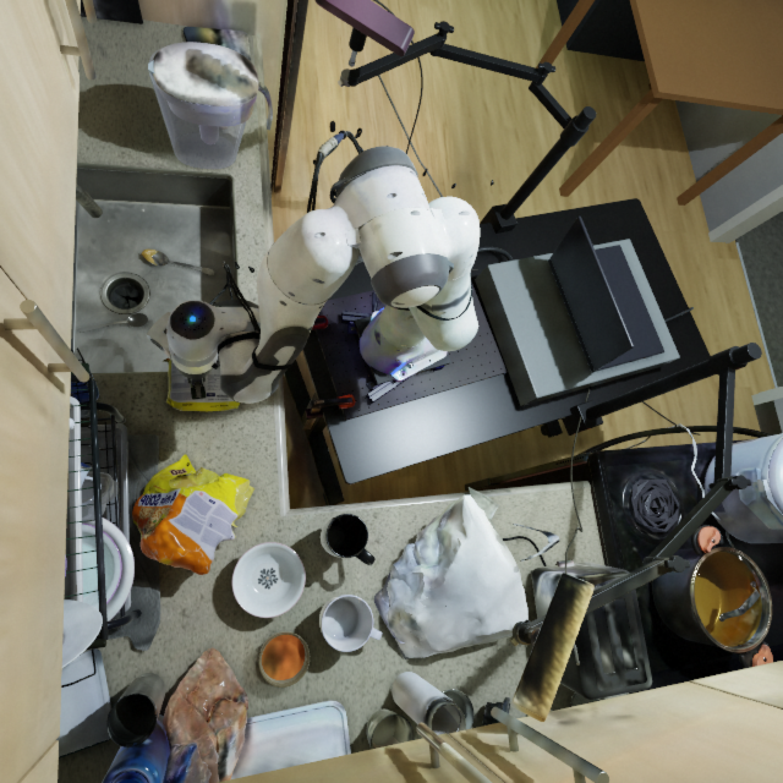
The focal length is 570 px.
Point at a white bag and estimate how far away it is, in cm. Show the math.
Position in the image: (470, 598)
Edges: (374, 599), (511, 555)
Apparent size = sqrt((511 - 374)^2 + (599 - 555)^2) = 144 px
Real size ≈ 32.2 cm
Distance from the camera = focal length * real size / apparent size = 570 * 32.2 / 144 = 127.5 cm
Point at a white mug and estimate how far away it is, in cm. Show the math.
Position in the image: (346, 611)
Edges: (335, 597), (358, 648)
Apparent size = sqrt((358 - 335)^2 + (648 - 597)^2) = 56 px
Real size ≈ 11.1 cm
Distance from the camera = focal length * real size / apparent size = 570 * 11.1 / 56 = 113.0 cm
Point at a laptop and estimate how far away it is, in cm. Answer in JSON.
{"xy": [593, 307], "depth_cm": 136.4}
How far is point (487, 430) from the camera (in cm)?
146.2
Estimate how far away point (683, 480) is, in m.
1.52
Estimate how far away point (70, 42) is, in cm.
74.0
